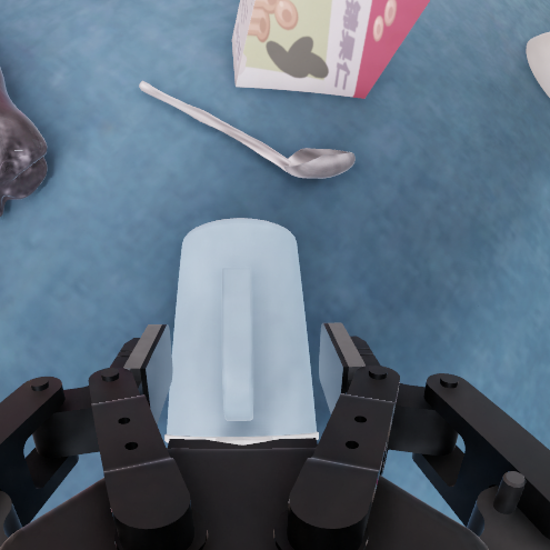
1. Please check if the pale blue cup at 248,390's width goes beyond 100 millimeters.
[1] Yes
[2] No
[2] No
2. How long is the pale blue cup at 248,390 at its longest point?
[1] 37 millimeters
[2] 63 millimeters
[3] 106 millimeters
[3] 106 millimeters
3. Distance of the silver spoon from the lens?
[1] 274 millimeters
[2] 420 millimeters
[3] 644 millimeters
[4] 988 millimeters
[1] 274 millimeters
4. From where this photo was taken, how far away is the pale blue cup at 248,390?
[1] 177 millimeters
[2] 363 millimeters
[1] 177 millimeters
